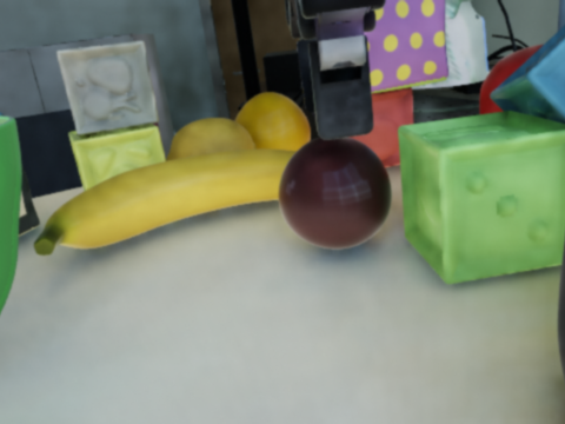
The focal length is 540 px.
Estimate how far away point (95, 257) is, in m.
0.29
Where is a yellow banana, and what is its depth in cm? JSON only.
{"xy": [91, 225], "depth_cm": 28.0}
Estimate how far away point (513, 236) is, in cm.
21.2
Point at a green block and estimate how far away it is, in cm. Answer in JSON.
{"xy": [486, 186], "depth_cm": 20.4}
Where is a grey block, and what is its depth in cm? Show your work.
Position in the image: (112, 98)
Endpoints: (67, 93), (151, 79)
Span in pixels = √((151 − 67)² + (93 − 79)²) = 85 px
Actual span ≈ 5.4 cm
Distance from the camera = focal length × actual span ÷ span in pixels = 540 × 5.4 ÷ 85 = 34.3 cm
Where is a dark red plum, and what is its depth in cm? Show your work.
Position in the image: (350, 174)
Endpoints: (278, 191), (391, 195)
Span in pixels = √((391 − 278)² + (195 − 191)²) = 113 px
Actual span ≈ 5.3 cm
Distance from the camera = focal length × actual span ÷ span in pixels = 540 × 5.3 ÷ 113 = 25.3 cm
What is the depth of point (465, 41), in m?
0.71
